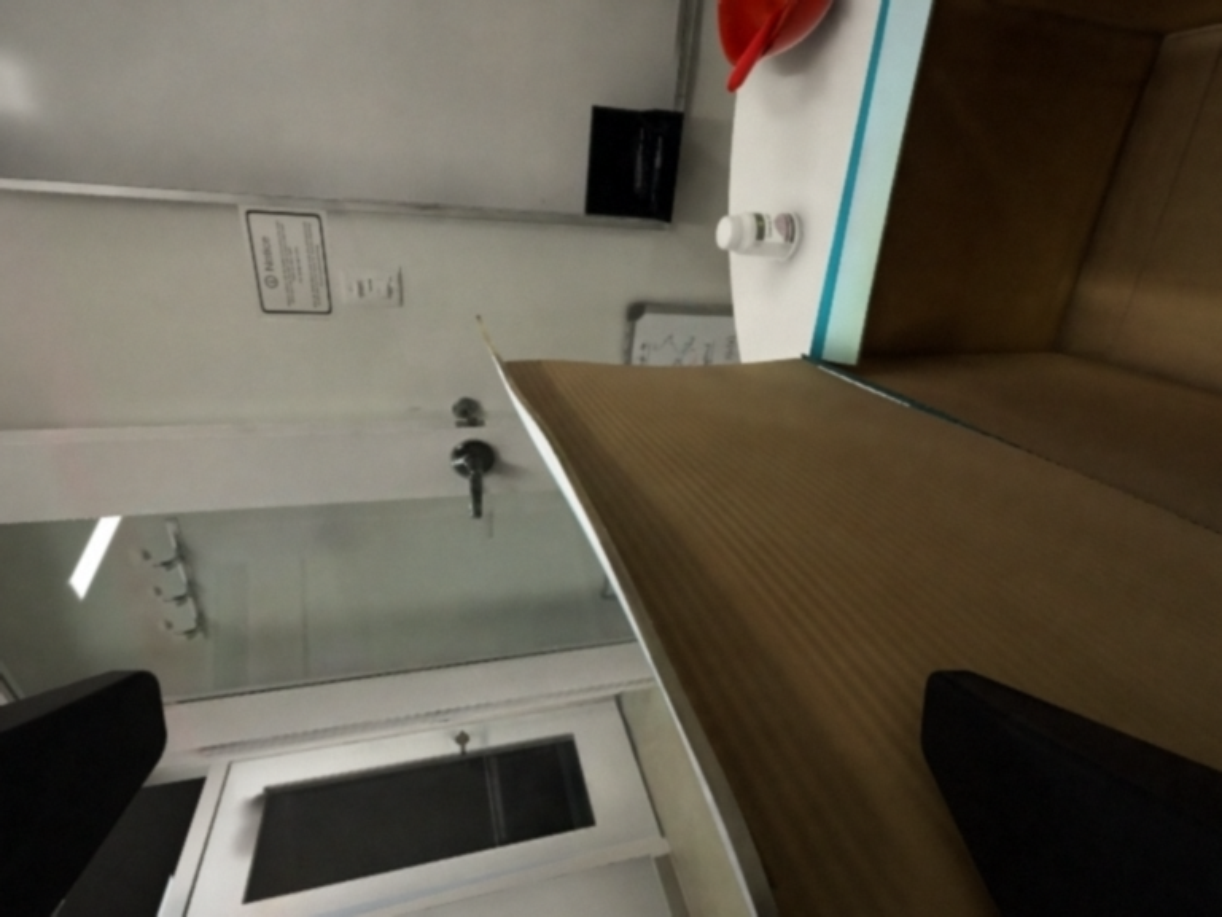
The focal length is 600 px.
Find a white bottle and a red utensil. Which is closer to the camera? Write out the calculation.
White bottle: pixel (734, 231), depth ≈ 55.0 cm
Red utensil: pixel (766, 34), depth ≈ 49.4 cm
Depths: 49.4 < 55.0
Closer: red utensil
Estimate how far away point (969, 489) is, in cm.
15.2
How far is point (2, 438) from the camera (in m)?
1.017
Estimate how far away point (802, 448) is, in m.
0.174
